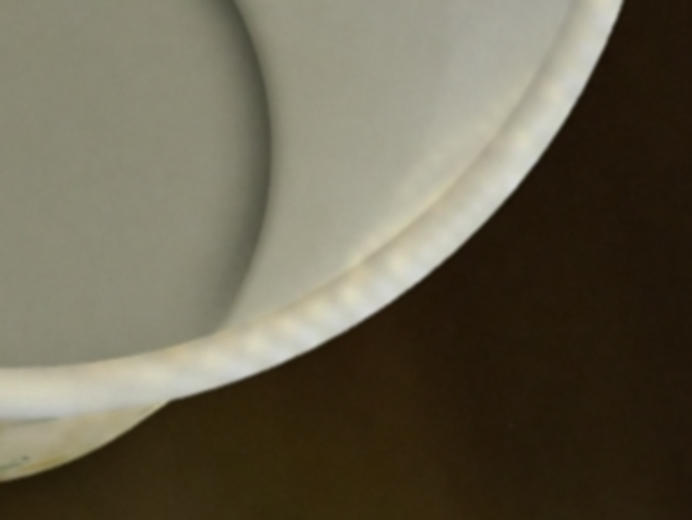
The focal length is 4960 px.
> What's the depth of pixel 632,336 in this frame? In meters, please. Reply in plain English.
Depth: 0.447m.
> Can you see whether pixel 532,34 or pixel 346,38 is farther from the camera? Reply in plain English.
Pixel 346,38 is the farther one.
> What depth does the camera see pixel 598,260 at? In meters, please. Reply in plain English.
Its depth is about 0.448m.
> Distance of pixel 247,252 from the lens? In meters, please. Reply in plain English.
0.437m, roughly.
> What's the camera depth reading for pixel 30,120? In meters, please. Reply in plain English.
I'd say 0.438m.
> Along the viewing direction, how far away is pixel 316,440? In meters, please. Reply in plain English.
0.441m or so.
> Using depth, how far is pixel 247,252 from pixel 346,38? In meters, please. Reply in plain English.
Just about 0.031m.
